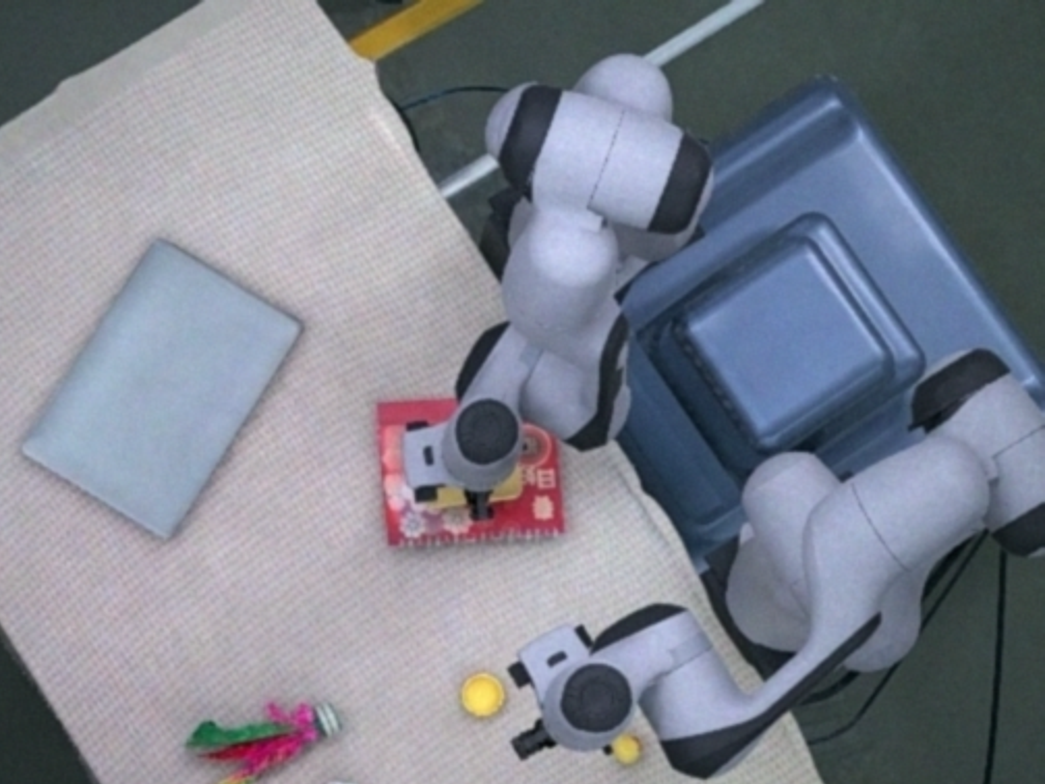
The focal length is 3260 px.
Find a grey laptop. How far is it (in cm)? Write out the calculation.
Pixel: (227, 353)
Edges: (93, 496), (231, 278)
Apparent size = sqrt((231 - 93)**2 + (496 - 278)**2) = 258 px
True size ~ 30.8 cm
Distance = focal length * true size / apparent size = 3260 * 30.8 / 258 = 389.2 cm
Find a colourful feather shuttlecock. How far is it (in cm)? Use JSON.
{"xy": [243, 780], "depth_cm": 381.4}
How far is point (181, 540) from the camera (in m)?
3.857
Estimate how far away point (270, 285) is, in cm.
389.8
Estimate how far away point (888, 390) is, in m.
3.952
